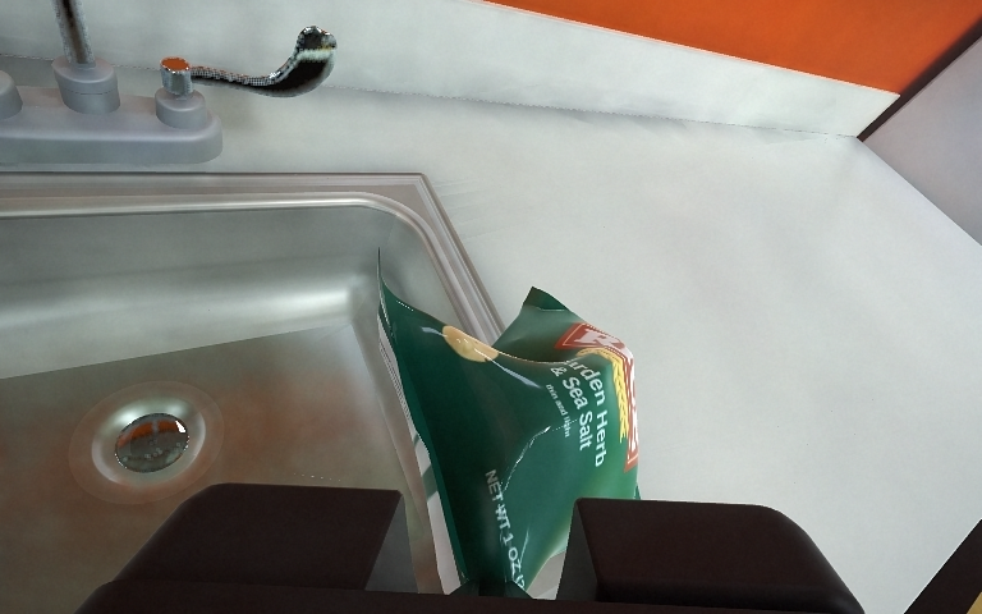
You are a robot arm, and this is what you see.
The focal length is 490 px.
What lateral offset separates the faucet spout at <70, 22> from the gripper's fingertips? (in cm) Left 25.2 cm.
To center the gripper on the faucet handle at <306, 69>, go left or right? Left.
